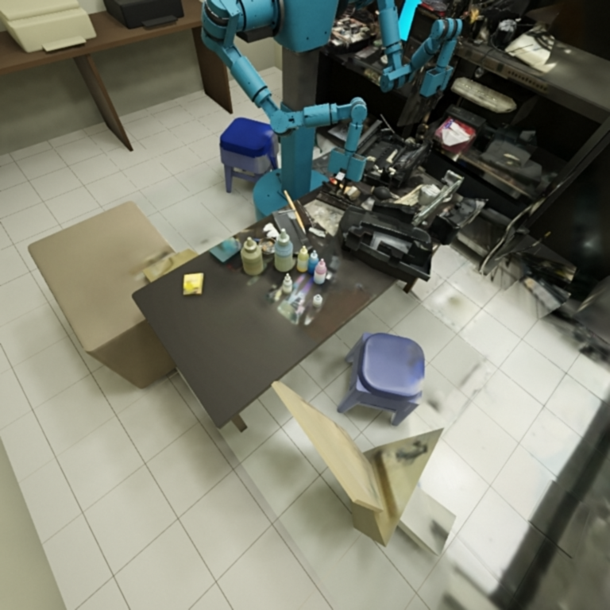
Measured from the camera, the closer of the tissue box at pixel <445, 135> and the blue plastic stool at pixel <249, 141> is the tissue box.
In camera coordinates, the spot at <484, 187> has a depth of 1.99m.
From the camera, the spot at <167, 204> is more distant than the spot at <91, 361> by 0.63m.
The actual distance between the blue plastic stool at pixel <249, 141> and the tissue box at pixel <445, 135> is close to 1.22m.
Measured from the camera, the spot at <37, 487> is 1.40m away.
The spot at <55, 254> and the spot at <37, 487> sit about 1.05m from each other.
